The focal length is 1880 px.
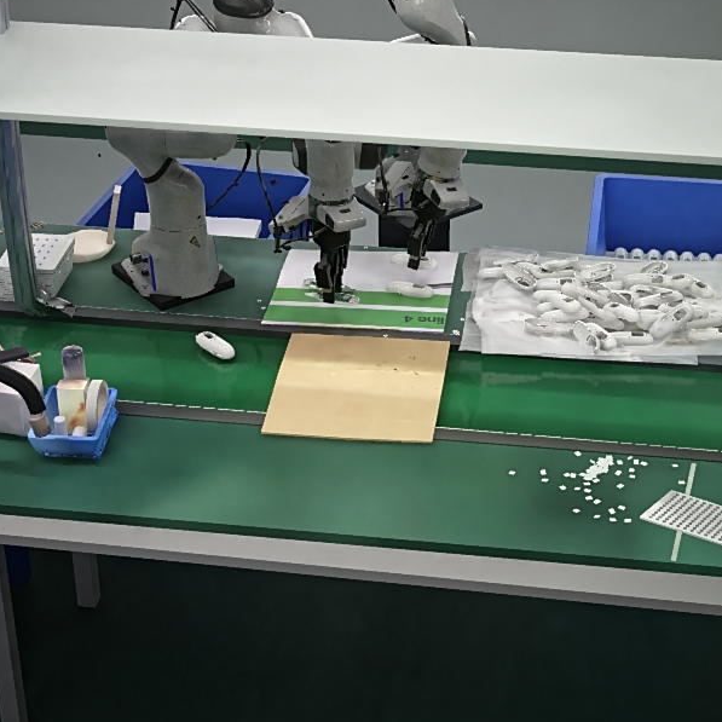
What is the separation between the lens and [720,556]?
117.49 inches

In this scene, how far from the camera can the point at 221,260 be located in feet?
12.801

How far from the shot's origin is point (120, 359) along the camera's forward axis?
358.5 cm

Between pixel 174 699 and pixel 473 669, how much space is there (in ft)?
2.044

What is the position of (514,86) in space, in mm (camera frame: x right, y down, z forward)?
(259, -464, 3162)

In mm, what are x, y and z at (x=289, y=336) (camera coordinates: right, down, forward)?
(-138, -47, 3636)

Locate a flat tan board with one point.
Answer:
[317, 388]

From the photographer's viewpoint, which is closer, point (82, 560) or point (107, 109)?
point (107, 109)

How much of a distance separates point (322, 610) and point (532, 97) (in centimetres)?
144.6

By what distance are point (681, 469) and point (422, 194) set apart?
0.823m

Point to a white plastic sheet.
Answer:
(496, 301)

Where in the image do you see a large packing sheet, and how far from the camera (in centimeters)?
(475, 333), 361.0 centimeters

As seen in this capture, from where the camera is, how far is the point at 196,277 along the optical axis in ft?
12.240

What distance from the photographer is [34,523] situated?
3.136 m

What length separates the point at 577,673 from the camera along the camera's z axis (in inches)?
154.04

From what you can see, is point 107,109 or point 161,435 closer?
point 107,109

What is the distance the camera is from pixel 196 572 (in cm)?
423.9

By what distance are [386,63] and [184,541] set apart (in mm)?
896

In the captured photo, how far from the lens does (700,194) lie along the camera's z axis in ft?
14.942

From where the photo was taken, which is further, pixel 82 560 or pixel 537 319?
pixel 82 560
